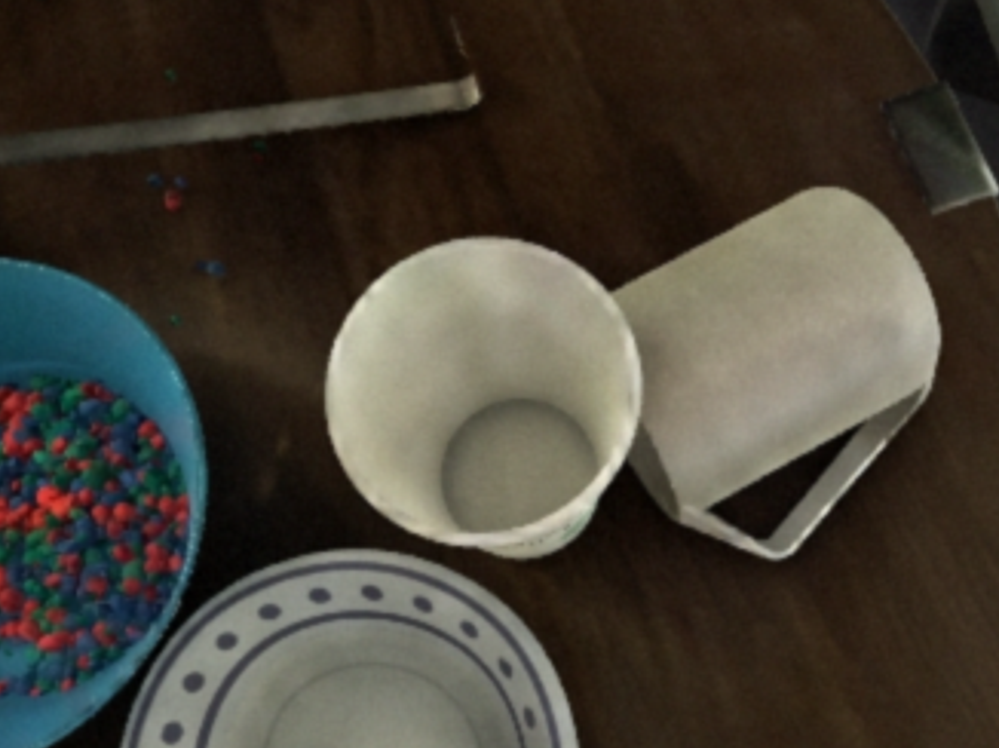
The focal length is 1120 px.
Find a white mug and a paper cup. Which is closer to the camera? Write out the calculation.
White mug: pixel (822, 292), depth ≈ 34.3 cm
Paper cup: pixel (479, 409), depth ≈ 41.9 cm
Compare the depths: 34.3 < 41.9
Closer: white mug
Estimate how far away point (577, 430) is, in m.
0.413
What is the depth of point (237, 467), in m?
0.430
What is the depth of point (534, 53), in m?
0.464
